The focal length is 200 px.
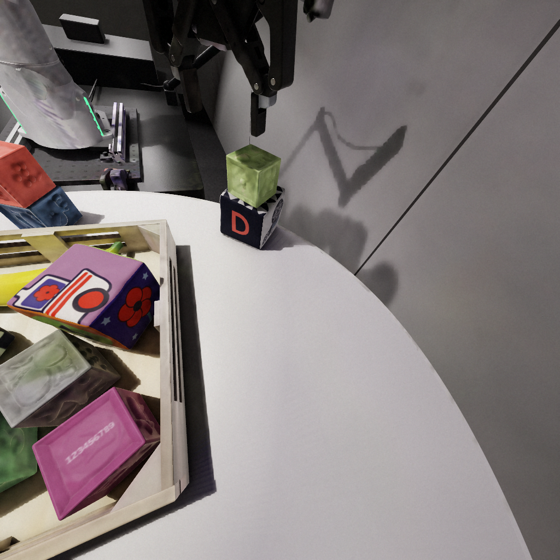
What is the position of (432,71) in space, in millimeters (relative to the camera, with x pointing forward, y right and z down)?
(459, 349, -477)

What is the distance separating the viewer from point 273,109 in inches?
46.91

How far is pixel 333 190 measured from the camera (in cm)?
85.4

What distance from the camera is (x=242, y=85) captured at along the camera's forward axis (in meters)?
1.559

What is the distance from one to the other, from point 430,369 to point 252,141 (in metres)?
1.869

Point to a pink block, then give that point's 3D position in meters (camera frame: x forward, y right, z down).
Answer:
[125, 417], at (0.158, -0.122, 0.108)

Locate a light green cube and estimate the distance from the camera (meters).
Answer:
(258, 186), 0.265 meters

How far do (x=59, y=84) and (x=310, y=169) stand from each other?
2.738 ft

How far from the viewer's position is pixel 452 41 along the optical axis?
0.419 meters

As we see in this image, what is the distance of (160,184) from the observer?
1.737 ft

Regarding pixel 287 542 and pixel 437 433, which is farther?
pixel 437 433

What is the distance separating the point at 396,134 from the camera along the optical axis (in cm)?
56.4

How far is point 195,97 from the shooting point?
0.776 feet

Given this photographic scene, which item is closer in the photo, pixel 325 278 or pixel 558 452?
pixel 325 278

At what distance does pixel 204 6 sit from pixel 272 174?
0.150m

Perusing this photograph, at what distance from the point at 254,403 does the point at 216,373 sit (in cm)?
5.5

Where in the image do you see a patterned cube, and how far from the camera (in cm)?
(247,231), 32.9 cm

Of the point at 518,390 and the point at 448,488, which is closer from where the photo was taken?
the point at 448,488

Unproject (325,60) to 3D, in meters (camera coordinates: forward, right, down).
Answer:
(0.743, 0.169, -0.810)

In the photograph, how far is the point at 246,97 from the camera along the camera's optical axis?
1.530m
